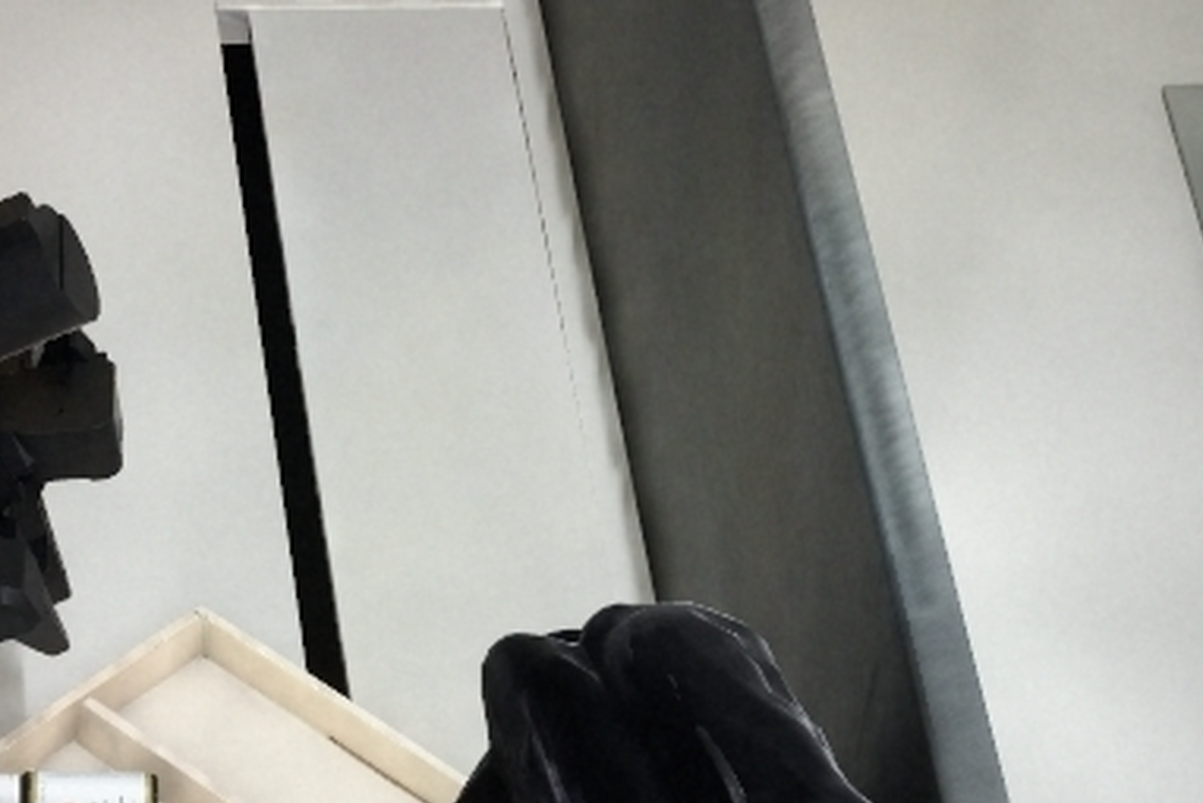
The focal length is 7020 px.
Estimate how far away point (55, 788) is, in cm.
326.6
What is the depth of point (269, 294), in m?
3.761
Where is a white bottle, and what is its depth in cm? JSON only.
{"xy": [105, 791], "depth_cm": 326.8}
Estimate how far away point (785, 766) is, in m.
2.667
